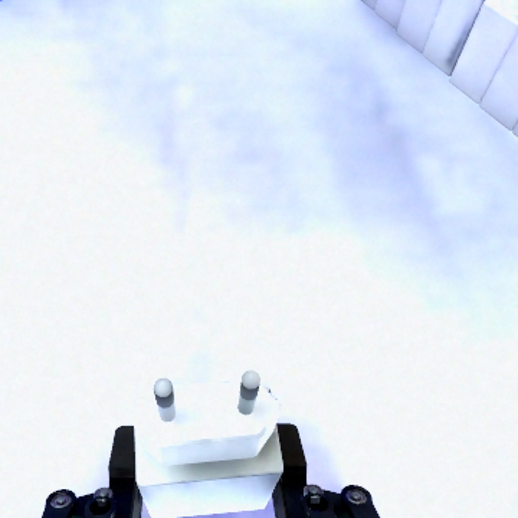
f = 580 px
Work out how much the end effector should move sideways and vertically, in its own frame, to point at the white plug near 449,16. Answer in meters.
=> 0.131 m to the right and 0.124 m up.
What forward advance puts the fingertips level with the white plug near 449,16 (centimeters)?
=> About 19.3 cm.
